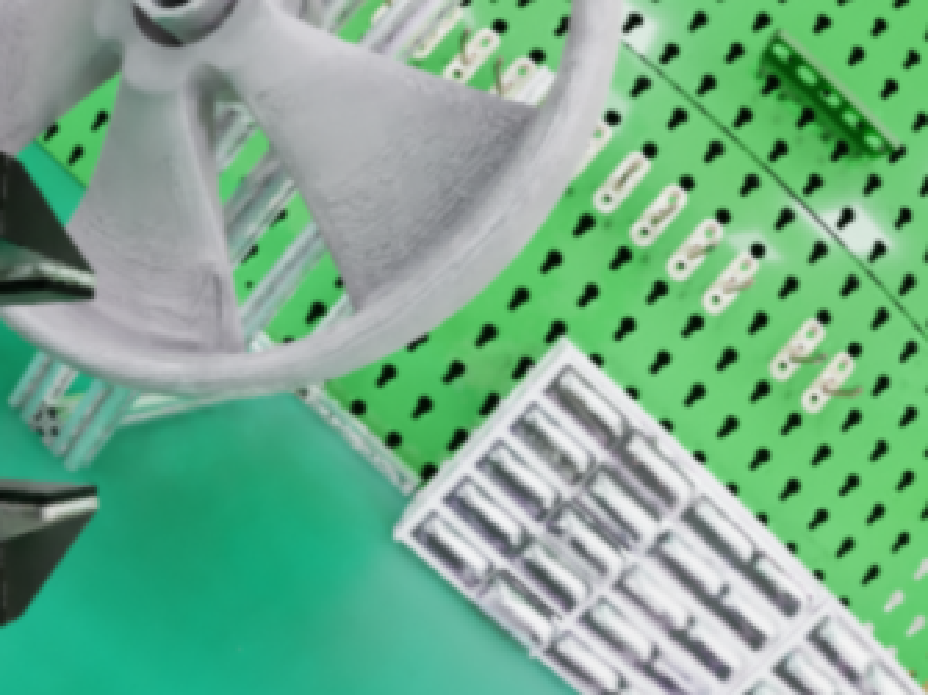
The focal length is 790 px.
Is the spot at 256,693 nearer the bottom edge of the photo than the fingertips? Yes.
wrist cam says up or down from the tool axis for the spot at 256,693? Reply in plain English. Down, toward the spot at 256,693.
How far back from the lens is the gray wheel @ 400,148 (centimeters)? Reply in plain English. It's about 25.8 cm away.
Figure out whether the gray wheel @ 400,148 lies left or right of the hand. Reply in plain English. The answer is right.
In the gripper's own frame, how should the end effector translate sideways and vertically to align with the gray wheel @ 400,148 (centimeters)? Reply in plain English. It's 6.8 cm right and 8.2 cm up.
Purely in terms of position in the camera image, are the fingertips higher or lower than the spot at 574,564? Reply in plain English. The fingertips are higher in the camera image.
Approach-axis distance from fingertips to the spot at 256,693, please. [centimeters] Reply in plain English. 21.2 cm or so.
